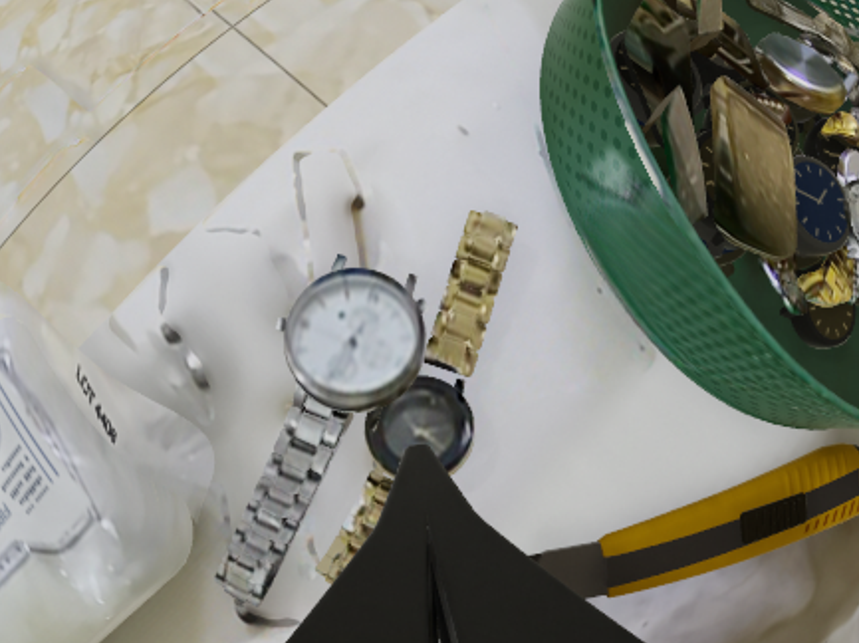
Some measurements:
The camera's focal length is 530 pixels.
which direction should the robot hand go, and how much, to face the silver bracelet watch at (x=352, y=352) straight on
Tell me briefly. Move 15 millimetres left and 6 millimetres up to align with the silver bracelet watch at (x=352, y=352).
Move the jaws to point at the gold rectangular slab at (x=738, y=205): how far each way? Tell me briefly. Adjust 92 millimetres right and 48 millimetres up.
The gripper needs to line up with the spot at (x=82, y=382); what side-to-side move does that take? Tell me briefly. Roughly 95 millimetres left for the spot at (x=82, y=382).
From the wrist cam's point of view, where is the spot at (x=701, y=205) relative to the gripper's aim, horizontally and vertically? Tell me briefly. 80 millimetres right and 47 millimetres up, then it's aligned.
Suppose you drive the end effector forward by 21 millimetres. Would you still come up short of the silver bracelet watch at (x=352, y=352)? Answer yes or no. yes
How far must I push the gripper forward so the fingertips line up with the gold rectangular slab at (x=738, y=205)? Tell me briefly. Around 35 millimetres forward.
